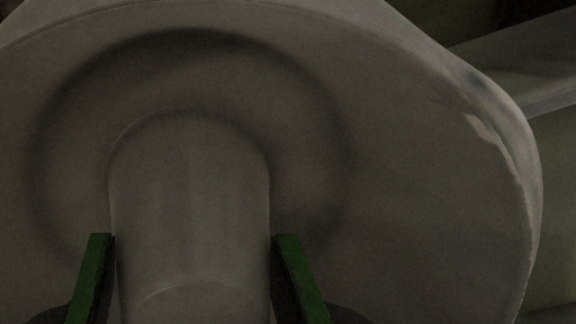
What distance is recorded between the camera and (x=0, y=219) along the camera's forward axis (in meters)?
0.132

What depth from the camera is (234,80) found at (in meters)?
0.153

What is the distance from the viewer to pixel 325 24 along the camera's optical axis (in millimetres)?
89

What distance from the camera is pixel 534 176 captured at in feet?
0.397

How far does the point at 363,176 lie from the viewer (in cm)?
17.7

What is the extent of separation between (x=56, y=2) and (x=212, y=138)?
0.272 feet

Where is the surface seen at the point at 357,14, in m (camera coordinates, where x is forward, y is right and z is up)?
(0.083, 0.013, 0.030)

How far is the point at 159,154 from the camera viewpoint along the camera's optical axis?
0.439 ft

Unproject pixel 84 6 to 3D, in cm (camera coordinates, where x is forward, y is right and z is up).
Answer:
(6.6, -3.9, 3.0)

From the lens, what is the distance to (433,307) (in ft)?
0.522

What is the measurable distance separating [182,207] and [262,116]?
0.061m

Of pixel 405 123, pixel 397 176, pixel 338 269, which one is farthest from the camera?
pixel 338 269

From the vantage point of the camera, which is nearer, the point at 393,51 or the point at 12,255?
the point at 393,51

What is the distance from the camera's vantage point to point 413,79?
0.105 meters

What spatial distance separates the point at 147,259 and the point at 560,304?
0.344 m

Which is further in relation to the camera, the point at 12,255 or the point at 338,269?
the point at 338,269

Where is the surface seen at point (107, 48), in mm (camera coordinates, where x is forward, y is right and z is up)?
(129, -67, 41)

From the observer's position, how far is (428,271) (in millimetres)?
160

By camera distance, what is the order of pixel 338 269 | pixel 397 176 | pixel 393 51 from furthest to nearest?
1. pixel 338 269
2. pixel 397 176
3. pixel 393 51

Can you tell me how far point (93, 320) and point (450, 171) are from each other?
107 millimetres

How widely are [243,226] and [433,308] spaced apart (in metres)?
0.075

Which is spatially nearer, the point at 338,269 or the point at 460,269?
the point at 460,269

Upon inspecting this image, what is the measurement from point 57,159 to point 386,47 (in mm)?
132
